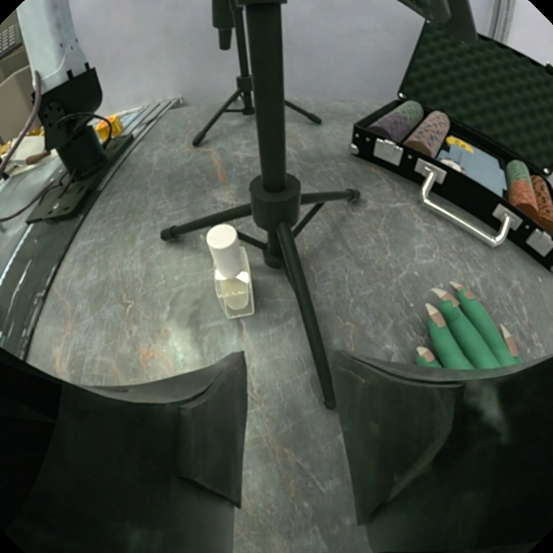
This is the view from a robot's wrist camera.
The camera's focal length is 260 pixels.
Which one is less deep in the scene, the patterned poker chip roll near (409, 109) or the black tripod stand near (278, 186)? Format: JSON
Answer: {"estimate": "black tripod stand"}
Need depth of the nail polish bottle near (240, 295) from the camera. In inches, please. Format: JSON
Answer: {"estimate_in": 5.7}
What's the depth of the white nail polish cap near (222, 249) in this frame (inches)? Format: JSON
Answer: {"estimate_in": 4.8}
